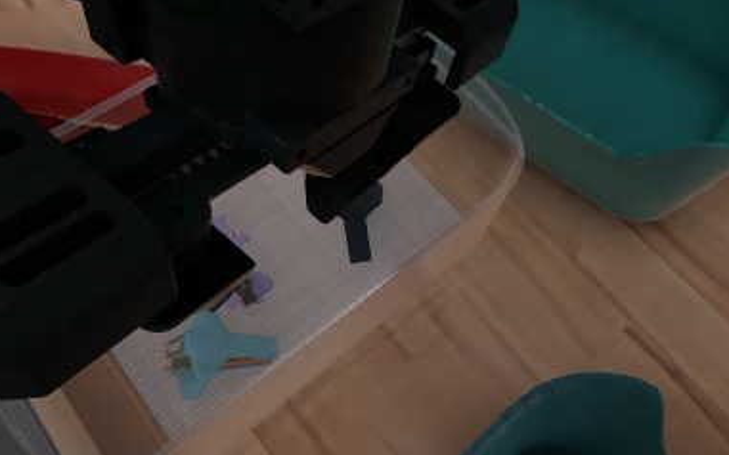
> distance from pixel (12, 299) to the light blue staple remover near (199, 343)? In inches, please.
about 7.9 in
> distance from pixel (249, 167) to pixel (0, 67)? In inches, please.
about 11.9 in
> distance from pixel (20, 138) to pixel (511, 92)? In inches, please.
about 9.8 in
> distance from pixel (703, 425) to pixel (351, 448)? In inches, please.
about 7.8 in
